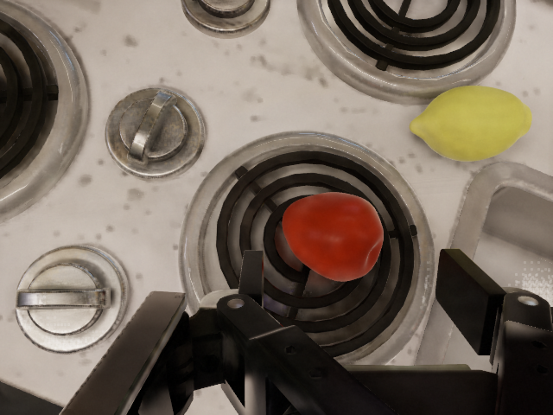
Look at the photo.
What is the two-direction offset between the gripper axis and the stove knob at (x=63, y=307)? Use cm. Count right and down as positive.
(-12.7, 3.2)
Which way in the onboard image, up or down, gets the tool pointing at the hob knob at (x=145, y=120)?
up
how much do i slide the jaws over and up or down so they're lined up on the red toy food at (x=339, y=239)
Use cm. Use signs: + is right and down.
(-0.3, -0.7)
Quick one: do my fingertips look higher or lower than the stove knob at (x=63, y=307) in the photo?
higher
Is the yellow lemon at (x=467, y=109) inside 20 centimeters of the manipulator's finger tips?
yep
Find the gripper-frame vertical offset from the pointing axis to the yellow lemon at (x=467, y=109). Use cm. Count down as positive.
-5.3
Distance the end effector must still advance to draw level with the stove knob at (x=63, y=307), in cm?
1.9
